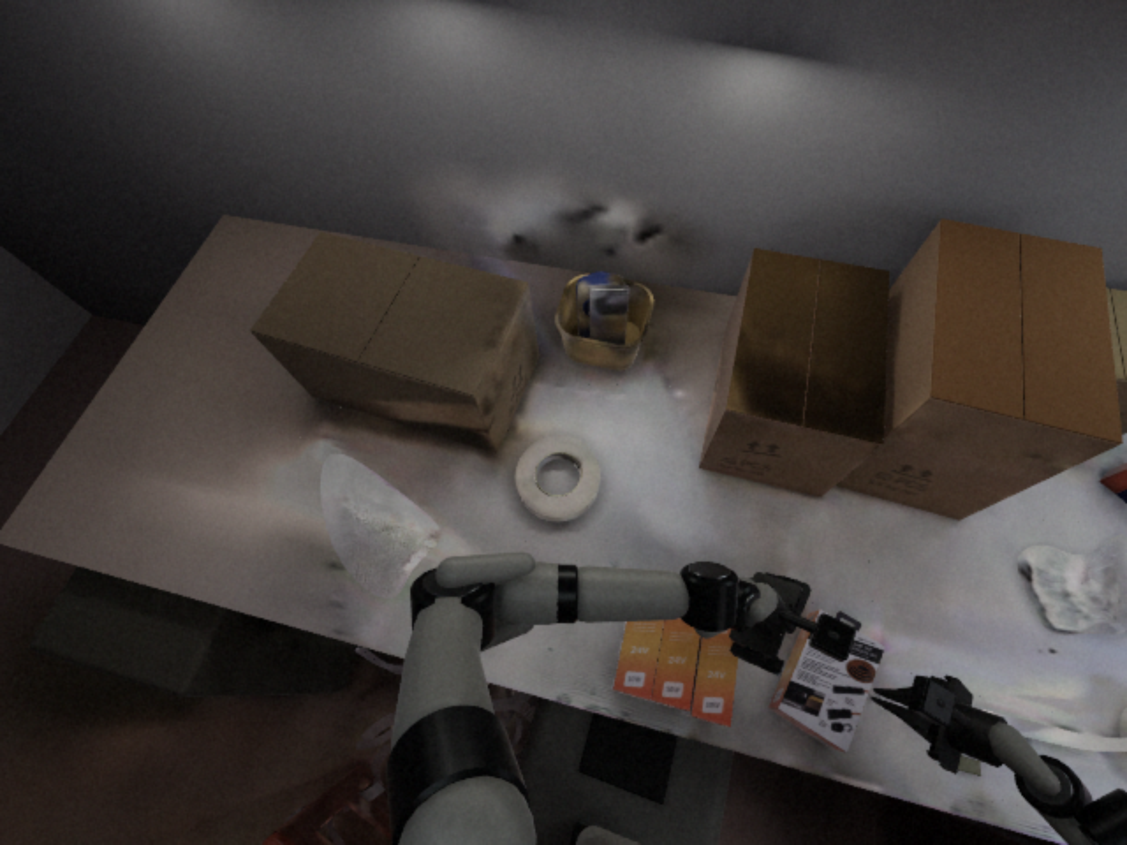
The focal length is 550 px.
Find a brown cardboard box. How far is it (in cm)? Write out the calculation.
Position in the image: (464, 330)
Opposite edges: (274, 294), (531, 374)
Size in pixels = sqrt((531 - 274)^2 + (374 - 294)^2) = 269 px
Actual size ≈ 47.8 cm
Depth = focal length * actual size / size in pixels = 550 * 47.8 / 269 = 97.7 cm
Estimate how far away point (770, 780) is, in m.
1.399
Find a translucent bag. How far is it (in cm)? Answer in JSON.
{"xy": [370, 555], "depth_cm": 98.2}
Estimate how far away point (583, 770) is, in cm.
125.2
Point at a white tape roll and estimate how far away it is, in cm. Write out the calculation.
Position in the image: (529, 477)
Opposite edges: (514, 477), (600, 477)
Size in pixels = 600 - 514 = 86 px
Actual size ≈ 15.9 cm
Depth = focal length * actual size / size in pixels = 550 * 15.9 / 86 = 101.7 cm
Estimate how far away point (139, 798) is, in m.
1.450
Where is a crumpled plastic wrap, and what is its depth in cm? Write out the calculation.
Position in the image: (1048, 581)
Opposite edges: (1072, 554), (1075, 633)
Size in pixels = sqrt((1075 - 1072)^2 + (633 - 554)^2) = 79 px
Actual size ≈ 13.0 cm
Depth = focal length * actual size / size in pixels = 550 * 13.0 / 79 = 90.5 cm
